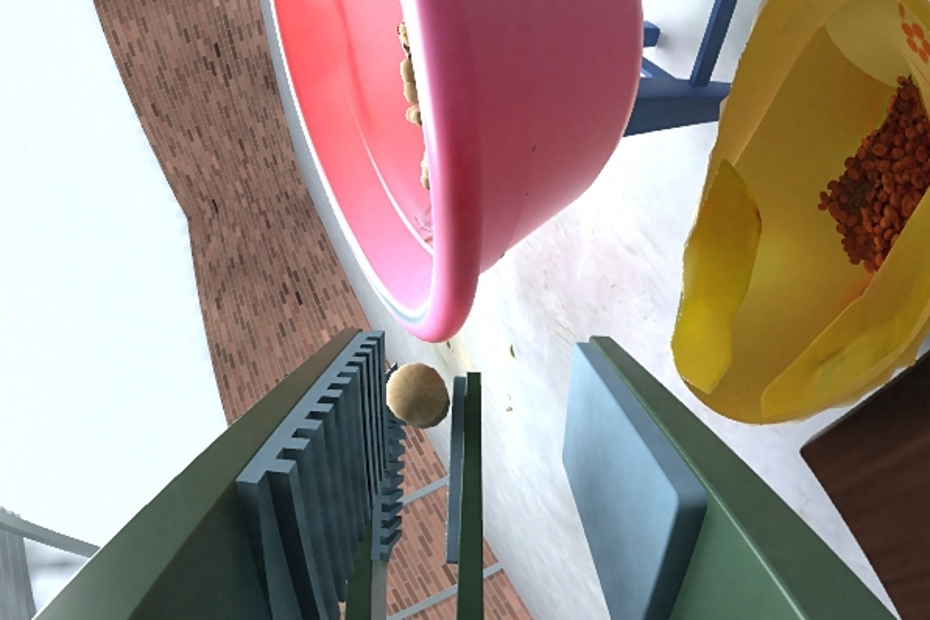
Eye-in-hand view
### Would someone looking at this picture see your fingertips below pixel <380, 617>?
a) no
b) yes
a) no

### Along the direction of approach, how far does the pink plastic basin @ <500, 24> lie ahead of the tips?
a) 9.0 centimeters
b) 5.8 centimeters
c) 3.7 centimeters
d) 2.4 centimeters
a) 9.0 centimeters

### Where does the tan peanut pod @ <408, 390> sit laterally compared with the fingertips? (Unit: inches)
left: 0.5 inches

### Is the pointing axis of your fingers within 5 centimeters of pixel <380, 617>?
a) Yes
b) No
b) No

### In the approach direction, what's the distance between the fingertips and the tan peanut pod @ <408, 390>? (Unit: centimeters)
1.5 centimeters

